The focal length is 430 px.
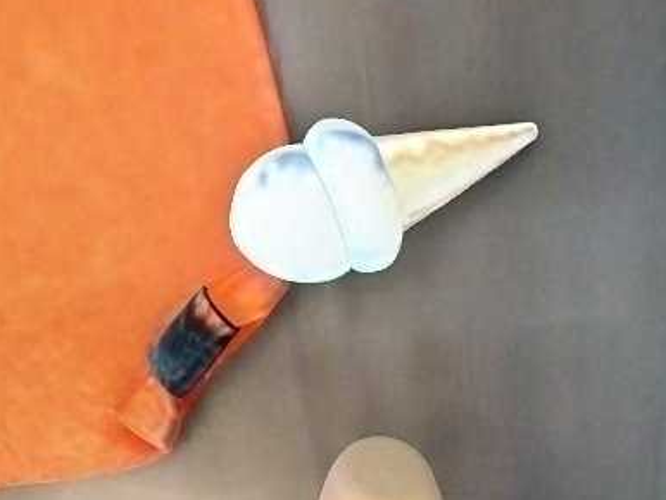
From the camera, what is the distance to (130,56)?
0.145 m

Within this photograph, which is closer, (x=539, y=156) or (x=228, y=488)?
(x=539, y=156)

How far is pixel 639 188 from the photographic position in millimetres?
139

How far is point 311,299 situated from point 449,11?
98 mm

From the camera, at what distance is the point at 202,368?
140 mm

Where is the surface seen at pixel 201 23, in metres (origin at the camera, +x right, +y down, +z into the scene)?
(-0.036, -0.063, 0.142)

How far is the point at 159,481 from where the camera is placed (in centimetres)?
16.5

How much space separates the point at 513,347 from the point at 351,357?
0.195 feet

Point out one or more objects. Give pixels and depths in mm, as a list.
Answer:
- white ice cream cone (354, 204): 107 mm

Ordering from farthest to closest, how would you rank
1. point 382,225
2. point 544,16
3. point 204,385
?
point 204,385
point 544,16
point 382,225

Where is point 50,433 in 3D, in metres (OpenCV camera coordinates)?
(-0.102, 0.069, 0.162)

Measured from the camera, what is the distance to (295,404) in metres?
0.157

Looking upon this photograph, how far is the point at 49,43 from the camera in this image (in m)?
0.146

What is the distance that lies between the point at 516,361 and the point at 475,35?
0.108m

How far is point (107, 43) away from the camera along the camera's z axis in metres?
0.145

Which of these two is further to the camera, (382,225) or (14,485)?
(14,485)

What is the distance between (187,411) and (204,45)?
0.120 m

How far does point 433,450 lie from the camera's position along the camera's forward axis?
0.155 m
